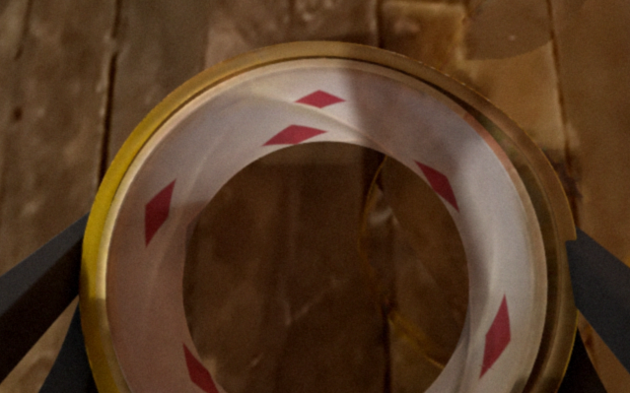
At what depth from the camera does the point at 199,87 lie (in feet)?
0.337

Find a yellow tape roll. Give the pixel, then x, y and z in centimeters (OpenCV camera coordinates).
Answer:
(513, 314), at (4.0, 2.4, 10.1)

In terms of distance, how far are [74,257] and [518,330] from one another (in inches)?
3.30

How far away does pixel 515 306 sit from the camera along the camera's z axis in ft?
0.332

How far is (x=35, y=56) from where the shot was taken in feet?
0.672

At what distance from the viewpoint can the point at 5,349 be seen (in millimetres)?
78

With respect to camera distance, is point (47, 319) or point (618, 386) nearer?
point (47, 319)

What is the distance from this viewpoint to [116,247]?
99 mm

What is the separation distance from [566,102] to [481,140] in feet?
0.385

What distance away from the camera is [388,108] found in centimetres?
11.6

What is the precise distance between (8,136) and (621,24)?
0.244 meters

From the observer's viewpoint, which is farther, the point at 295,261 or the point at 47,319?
the point at 295,261

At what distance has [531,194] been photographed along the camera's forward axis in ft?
0.333

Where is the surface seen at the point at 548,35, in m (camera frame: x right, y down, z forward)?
(0.093, -0.064, 0.199)

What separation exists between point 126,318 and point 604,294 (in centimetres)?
8.6

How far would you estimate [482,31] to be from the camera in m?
0.200

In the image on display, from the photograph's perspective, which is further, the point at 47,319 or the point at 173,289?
the point at 173,289

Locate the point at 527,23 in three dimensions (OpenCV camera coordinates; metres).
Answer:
(0.086, -0.070, 0.200)
